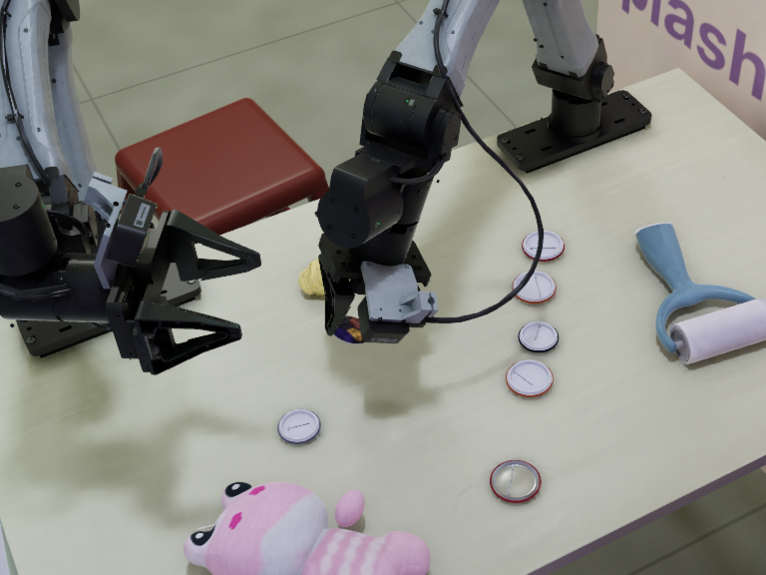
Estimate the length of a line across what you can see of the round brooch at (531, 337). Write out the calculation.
Actual size ≈ 4.4 cm
Opposite edges: (517, 337), (558, 337)
Size in the image = 558 - 517 = 41 px
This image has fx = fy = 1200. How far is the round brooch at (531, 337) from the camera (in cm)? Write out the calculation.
Distance from the camera = focal length * actual size / size in the image = 1200 * 4.4 / 41 = 128.8 cm
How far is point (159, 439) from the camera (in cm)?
123.8
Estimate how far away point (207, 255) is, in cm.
142.9
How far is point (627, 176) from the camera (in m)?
1.505
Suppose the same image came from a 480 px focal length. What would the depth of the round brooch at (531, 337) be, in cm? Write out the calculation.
Distance from the camera = focal length * actual size / size in the image = 480 * 4.4 / 41 = 51.5 cm
